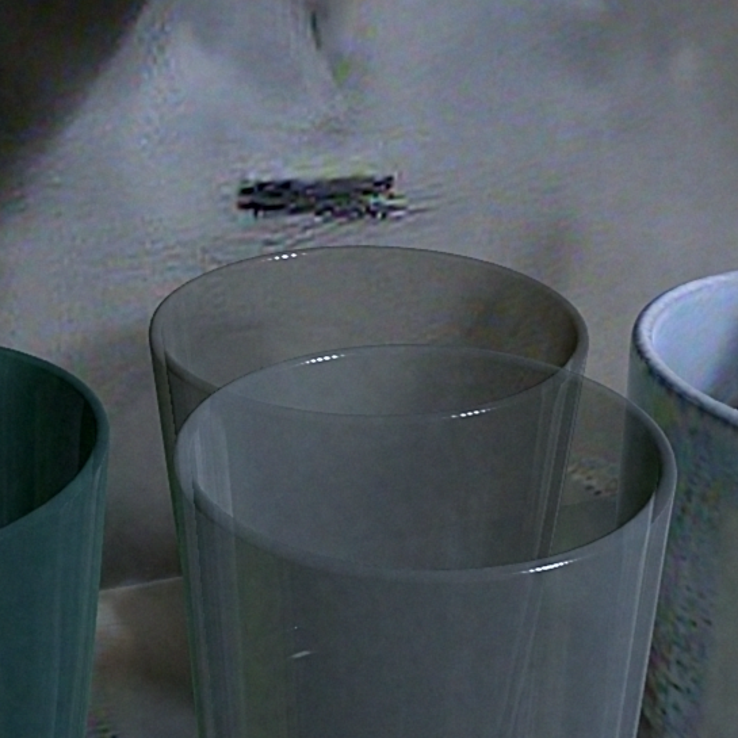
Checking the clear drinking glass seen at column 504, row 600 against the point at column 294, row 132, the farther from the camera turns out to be the point at column 294, row 132.
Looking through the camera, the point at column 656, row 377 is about 27 cm away.
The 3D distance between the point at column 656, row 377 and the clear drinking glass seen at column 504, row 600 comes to 8 cm.
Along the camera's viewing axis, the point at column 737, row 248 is 43 cm out.
